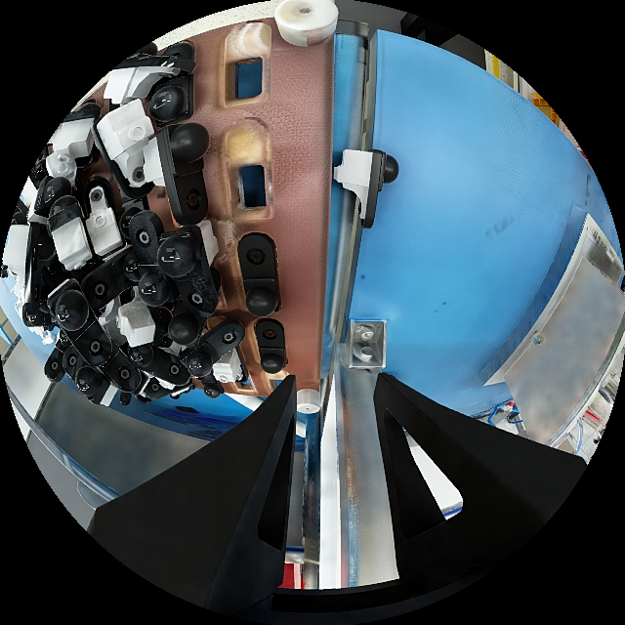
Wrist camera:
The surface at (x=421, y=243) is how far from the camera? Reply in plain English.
Roughly 6 inches.
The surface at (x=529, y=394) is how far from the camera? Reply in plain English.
Roughly 7 inches.
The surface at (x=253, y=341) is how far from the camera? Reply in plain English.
Roughly 7 inches.
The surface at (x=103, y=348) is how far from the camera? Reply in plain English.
Roughly 3 inches.
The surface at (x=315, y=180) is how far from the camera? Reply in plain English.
Roughly 4 inches.
